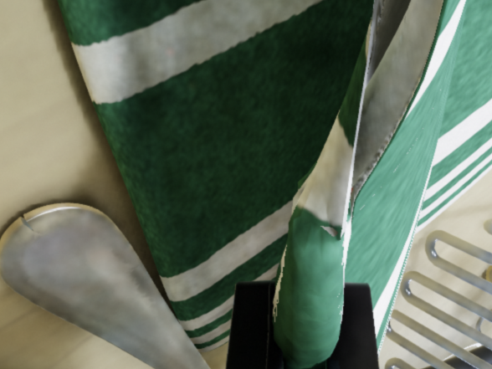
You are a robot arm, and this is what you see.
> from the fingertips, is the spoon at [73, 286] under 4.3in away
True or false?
True.
